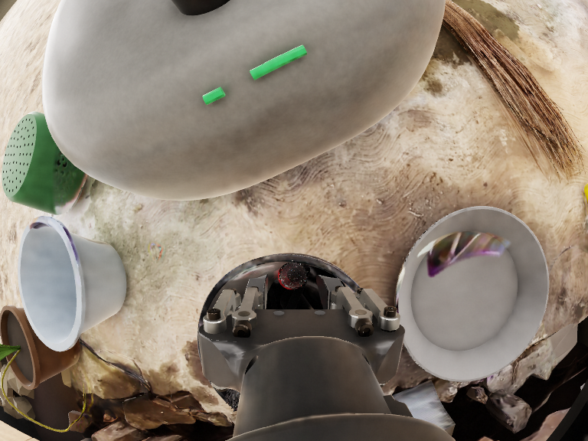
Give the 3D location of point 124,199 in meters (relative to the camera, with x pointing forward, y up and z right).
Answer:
(0.485, 0.040, -0.323)

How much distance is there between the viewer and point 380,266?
39.1 centimetres

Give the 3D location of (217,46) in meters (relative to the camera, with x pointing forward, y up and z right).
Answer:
(0.174, 0.123, -0.054)

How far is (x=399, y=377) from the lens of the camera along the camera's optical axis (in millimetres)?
370

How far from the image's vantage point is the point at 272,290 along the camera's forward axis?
0.403 m

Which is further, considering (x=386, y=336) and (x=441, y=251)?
(x=441, y=251)

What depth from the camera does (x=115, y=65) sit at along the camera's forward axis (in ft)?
0.612

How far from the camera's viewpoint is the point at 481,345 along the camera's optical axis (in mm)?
343

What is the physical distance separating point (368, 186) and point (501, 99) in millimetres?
289

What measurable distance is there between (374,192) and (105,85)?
0.354m

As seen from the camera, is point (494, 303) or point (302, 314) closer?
point (302, 314)

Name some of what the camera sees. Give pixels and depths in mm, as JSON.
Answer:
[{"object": "straw broom", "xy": [472, 32], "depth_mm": 349}, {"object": "stone", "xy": [514, 418], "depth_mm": 261}, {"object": "light grey basin", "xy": [441, 296], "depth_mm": 366}, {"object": "pale blue tub", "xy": [84, 289], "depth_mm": 328}, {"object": "small brush", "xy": [289, 272], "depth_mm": 219}]

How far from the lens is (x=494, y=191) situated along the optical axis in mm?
365

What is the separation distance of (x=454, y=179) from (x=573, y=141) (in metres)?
0.256

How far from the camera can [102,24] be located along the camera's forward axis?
197mm

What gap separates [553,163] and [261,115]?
0.461 metres

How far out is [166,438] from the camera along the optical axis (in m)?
0.470

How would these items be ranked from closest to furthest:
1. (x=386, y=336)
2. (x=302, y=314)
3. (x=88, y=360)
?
(x=386, y=336) → (x=302, y=314) → (x=88, y=360)
